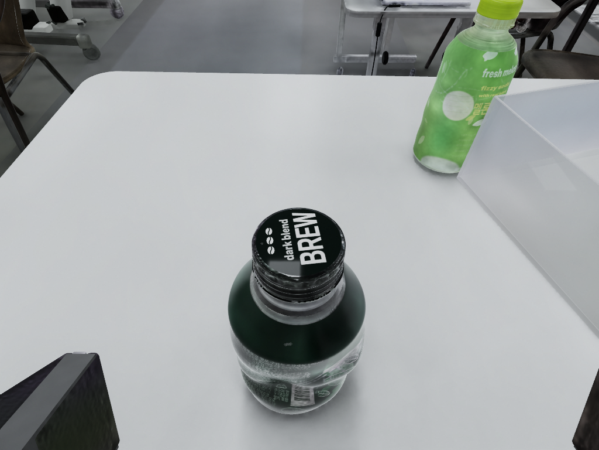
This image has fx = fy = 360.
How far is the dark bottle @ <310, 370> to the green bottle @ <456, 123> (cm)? 26.4 cm.
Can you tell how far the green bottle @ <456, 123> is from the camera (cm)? 32.4 cm.
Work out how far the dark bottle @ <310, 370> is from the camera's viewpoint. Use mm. 161 mm.
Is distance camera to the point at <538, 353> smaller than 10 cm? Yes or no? No.
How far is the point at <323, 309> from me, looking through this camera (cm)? 14.9 cm.
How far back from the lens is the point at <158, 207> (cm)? 33.6 cm.
